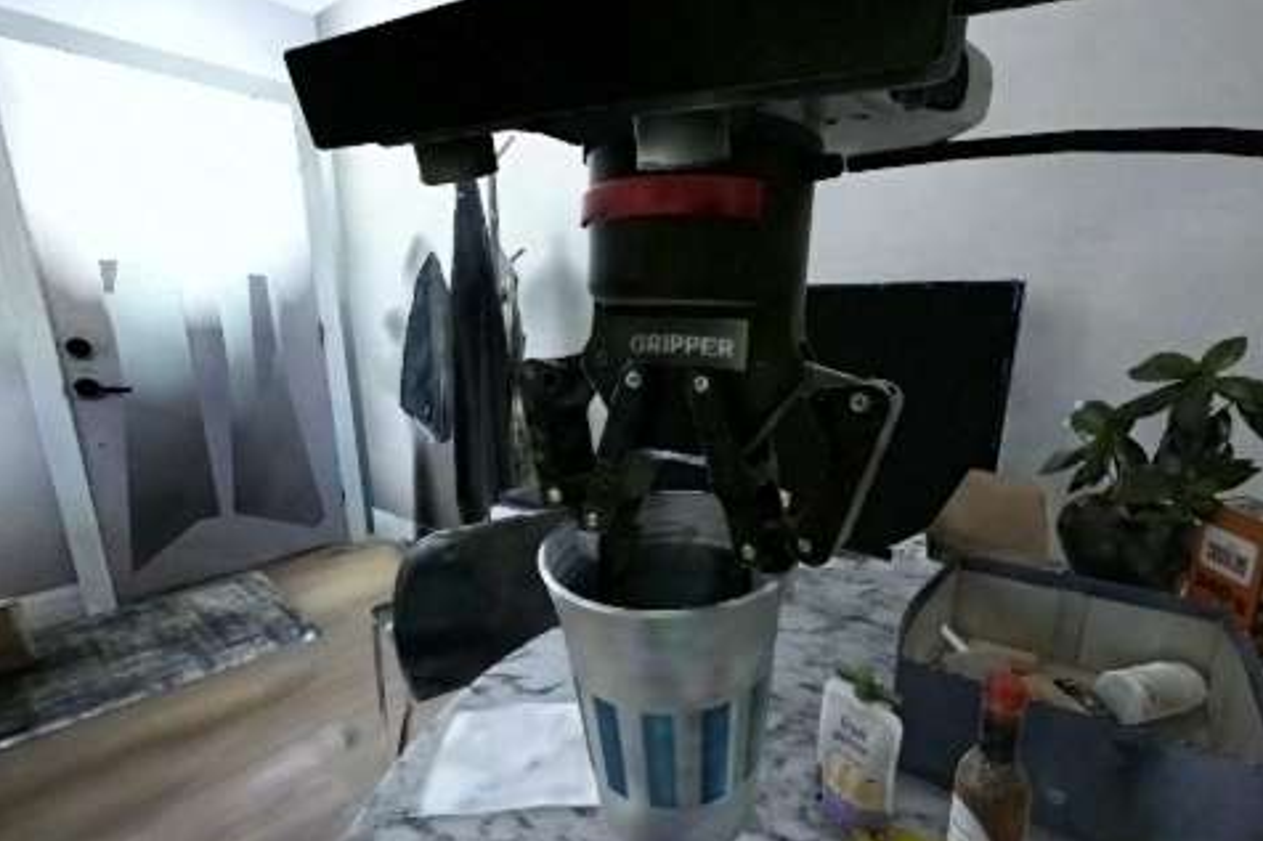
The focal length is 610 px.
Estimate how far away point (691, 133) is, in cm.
11.6
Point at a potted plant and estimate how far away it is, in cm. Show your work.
Pixel: (1152, 558)
Edge pixels: (1077, 403), (1216, 493)
Apparent span = √((1216 − 1077)² + (493 − 403)²) = 166 px
Real span ≈ 25.0 cm
Depth = focal length × real span ÷ apparent span = 610 × 25.0 ÷ 166 = 91.9 cm
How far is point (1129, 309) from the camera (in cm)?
119.1
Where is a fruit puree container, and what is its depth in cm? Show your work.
Pixel: (863, 728)
Edge pixels: (849, 824), (863, 703)
Apparent span = √((863 − 849)² + (824 − 703)²) = 122 px
Real span ≈ 10.3 cm
Depth = focal length × real span ÷ apparent span = 610 × 10.3 ÷ 122 = 51.5 cm
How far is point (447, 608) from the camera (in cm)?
111.3
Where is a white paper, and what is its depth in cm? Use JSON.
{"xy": [470, 770], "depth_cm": 57.6}
